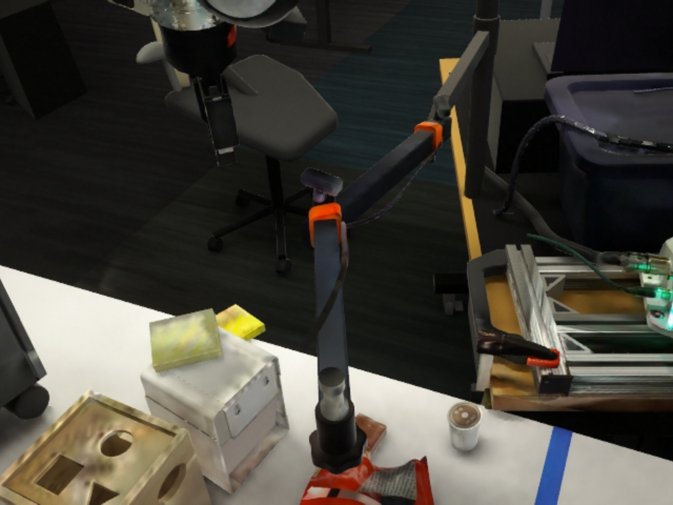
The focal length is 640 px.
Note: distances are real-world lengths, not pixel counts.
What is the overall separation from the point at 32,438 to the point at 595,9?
1.115m

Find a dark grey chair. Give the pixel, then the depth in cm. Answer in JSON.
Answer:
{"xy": [291, 127], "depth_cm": 203.5}

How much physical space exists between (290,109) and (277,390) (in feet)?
4.954

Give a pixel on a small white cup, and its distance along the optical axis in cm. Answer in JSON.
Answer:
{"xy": [467, 425], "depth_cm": 78.1}

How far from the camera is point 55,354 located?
0.995m

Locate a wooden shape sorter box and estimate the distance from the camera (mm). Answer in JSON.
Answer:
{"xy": [166, 480], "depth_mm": 764}

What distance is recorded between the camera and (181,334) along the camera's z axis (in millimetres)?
789

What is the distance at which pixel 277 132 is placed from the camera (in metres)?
2.017

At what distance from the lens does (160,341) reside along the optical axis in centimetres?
78.0

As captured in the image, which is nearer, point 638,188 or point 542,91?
point 638,188

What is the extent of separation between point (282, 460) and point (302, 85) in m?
1.729

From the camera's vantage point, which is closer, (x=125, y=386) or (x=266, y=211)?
(x=125, y=386)

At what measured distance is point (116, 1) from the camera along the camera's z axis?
2.100ft

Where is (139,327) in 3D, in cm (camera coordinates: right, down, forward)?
(-31.5, 12.0, 103.1)

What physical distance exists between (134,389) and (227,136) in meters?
0.439

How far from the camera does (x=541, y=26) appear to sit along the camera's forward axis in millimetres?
1471

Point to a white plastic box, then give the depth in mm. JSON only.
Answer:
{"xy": [208, 390], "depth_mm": 726}

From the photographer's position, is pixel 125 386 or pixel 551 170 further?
pixel 551 170

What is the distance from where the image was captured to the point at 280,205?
2475 mm

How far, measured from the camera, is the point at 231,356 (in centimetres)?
76.9

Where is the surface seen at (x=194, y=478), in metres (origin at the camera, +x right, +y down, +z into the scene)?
(-0.158, 0.251, 0.716)
